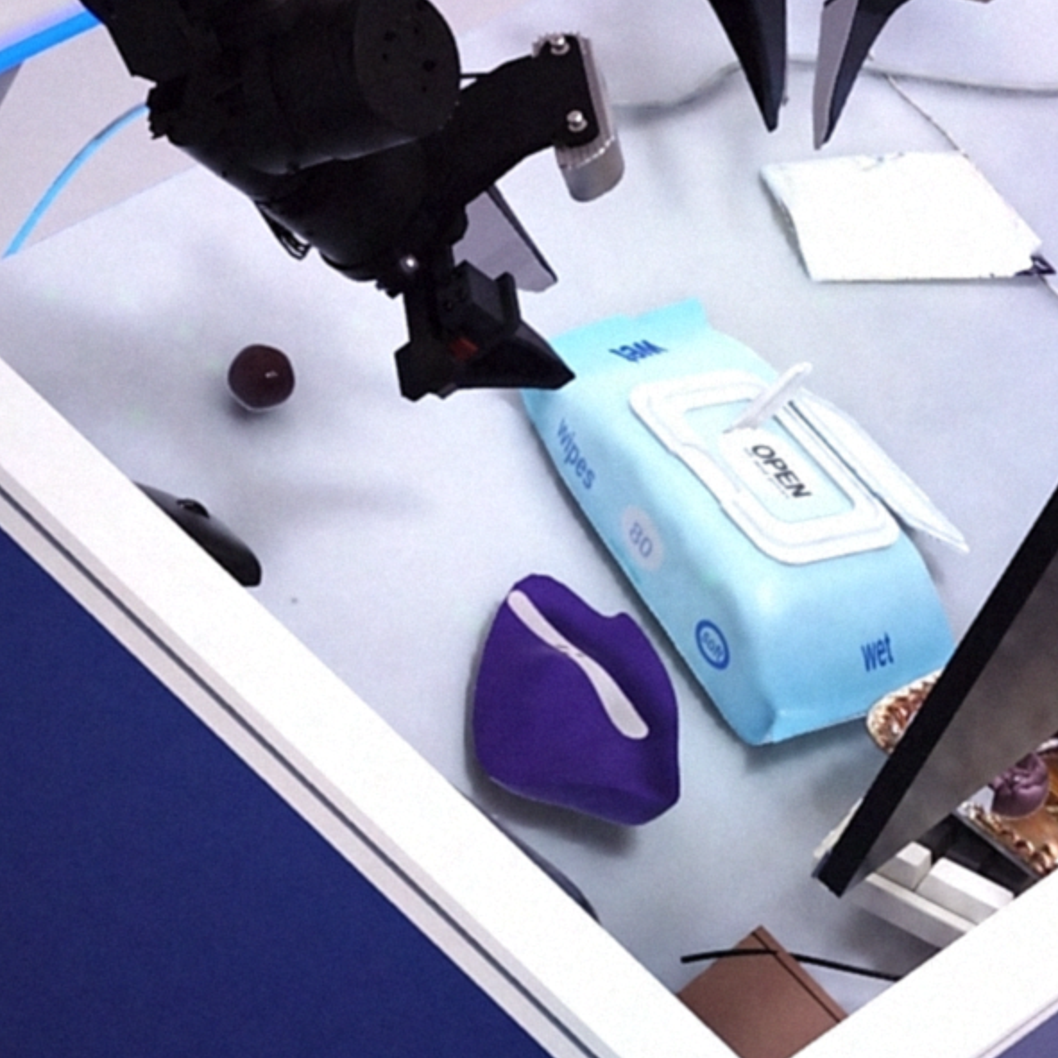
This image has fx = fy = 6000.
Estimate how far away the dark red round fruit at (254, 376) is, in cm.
255.9
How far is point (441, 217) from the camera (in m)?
2.361
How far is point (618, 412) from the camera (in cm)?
252.8
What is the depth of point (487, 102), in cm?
236.5
